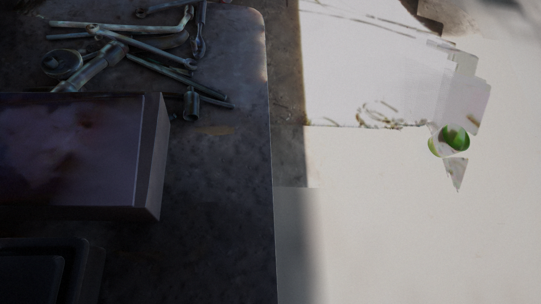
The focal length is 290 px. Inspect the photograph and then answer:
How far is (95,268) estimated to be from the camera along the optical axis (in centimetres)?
34.3

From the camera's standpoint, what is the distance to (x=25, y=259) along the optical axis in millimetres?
285

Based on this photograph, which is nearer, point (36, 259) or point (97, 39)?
point (36, 259)

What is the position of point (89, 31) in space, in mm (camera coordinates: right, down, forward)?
(-284, -189, 457)

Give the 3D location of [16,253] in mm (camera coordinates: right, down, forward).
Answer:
(-260, 103, 297)

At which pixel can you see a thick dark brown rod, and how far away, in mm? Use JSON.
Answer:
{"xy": [163, 42], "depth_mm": 500}

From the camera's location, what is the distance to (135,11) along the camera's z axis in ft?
1.736

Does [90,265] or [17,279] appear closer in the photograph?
[17,279]

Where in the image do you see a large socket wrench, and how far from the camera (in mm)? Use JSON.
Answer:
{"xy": [109, 55], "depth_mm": 458}

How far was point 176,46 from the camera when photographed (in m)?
0.518

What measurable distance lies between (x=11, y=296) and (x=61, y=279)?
0.039 metres

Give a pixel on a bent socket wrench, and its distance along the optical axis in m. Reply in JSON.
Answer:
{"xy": [187, 17], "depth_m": 0.528}

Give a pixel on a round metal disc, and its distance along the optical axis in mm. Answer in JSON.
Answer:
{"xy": [67, 64], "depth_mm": 428}

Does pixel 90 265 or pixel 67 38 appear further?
pixel 67 38

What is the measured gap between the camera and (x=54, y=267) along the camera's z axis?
287mm

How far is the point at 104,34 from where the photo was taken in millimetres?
463

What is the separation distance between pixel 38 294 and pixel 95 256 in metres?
0.069

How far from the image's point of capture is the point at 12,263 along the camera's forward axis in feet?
0.923

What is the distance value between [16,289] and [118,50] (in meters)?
0.354

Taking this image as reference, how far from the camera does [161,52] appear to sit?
49.2 centimetres

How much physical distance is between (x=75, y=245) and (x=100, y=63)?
0.928 ft

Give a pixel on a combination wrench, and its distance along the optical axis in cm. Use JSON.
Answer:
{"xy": [129, 39], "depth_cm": 47.8}
